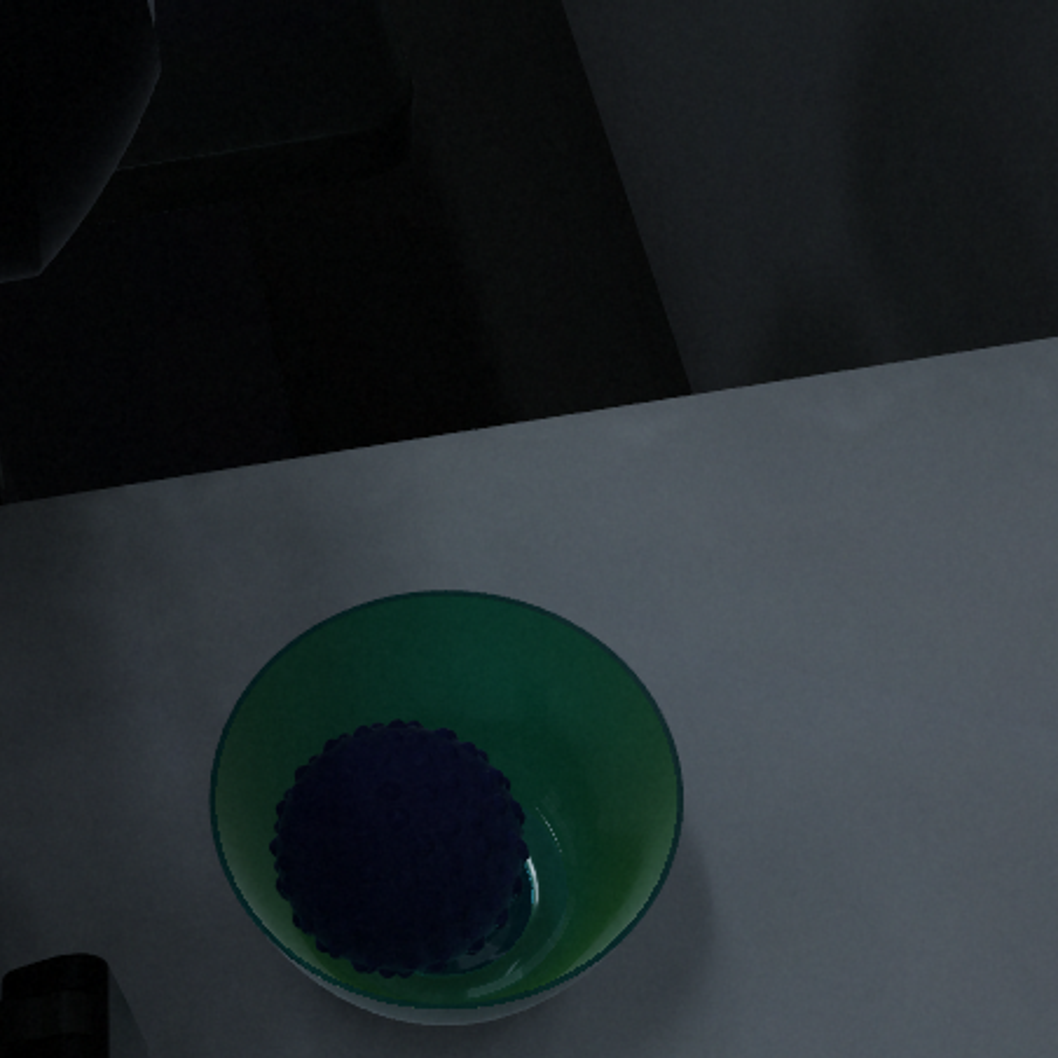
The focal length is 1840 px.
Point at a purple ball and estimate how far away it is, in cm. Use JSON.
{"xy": [389, 832], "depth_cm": 58.1}
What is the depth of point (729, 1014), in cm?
64.0
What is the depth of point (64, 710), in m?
0.705
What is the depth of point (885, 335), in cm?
120.9
